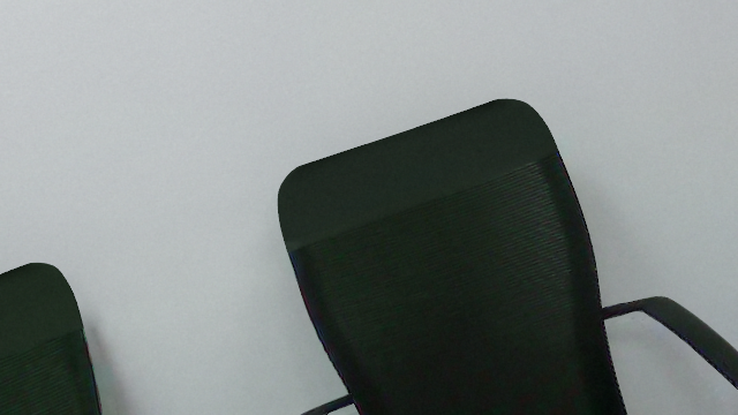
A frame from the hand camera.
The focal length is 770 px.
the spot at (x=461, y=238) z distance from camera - 1237 mm
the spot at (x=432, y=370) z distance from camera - 1199 mm
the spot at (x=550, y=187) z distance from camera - 1249 mm
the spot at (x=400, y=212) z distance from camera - 1253 mm
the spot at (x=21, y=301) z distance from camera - 1203 mm
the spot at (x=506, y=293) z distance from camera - 1215 mm
